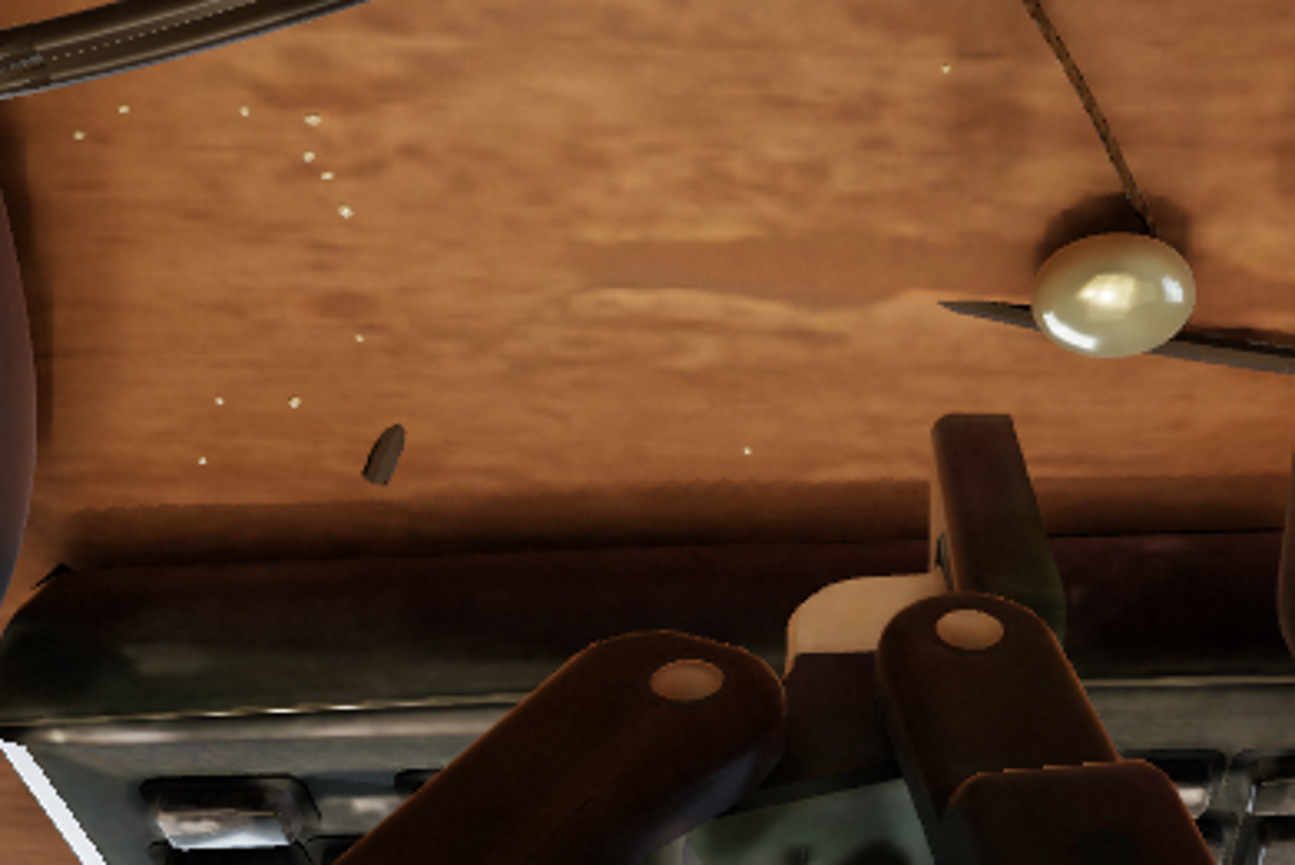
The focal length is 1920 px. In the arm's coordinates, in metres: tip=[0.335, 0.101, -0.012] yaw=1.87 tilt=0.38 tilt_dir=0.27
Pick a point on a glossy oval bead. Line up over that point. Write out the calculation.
Glossy oval bead: at (1117, 299)
Spot straight below the gripper: (1109, 291)
Gap right in the picture ≈ 0.001 m
Gap up in the picture ≈ -0.001 m
Picture right, in the arm's axes = (cos(yaw), sin(yaw)) = (cos(1.87), sin(1.87)) = (-0.295, 0.956)
Picture up, in the arm's axes = (-sin(yaw), cos(yaw)) = (-0.956, -0.295)
Move = gap right × picture right + gap up × picture up = 0.001 × (-0.295, 0.956) + (-0.001) × (-0.956, -0.295) = (0.001, 0.001) m
Goal = tip + move = (0.335, 0.101) + (0.001, 0.001) = (0.336, 0.102) m
Length of the move = √(0.001² + 0.001²) = 0.001 m
Lined up before moving (within 0.02 m)? 0.001 < 0.02, so yes
